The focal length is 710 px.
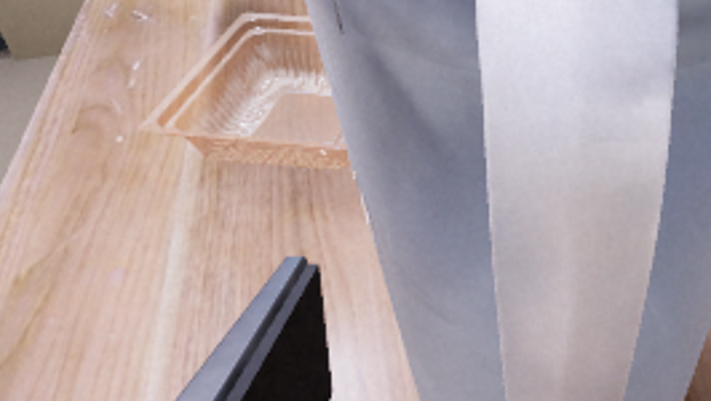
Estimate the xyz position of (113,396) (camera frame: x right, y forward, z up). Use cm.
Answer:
(-10.4, 38.7, -8.8)

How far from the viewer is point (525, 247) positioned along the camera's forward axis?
0.12 meters

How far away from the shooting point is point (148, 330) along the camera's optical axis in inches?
16.19

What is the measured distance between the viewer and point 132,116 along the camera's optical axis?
553mm

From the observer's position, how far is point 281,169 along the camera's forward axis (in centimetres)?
48.5

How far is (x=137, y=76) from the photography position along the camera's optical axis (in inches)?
23.28

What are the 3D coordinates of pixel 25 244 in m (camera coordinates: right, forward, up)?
(-0.178, 0.474, -0.020)

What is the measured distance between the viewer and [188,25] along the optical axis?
2.100 feet

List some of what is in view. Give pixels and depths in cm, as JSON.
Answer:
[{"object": "pitcher", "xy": [656, 78], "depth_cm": 10.5}]

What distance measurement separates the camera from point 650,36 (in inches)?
4.14

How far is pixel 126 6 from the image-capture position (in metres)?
0.68
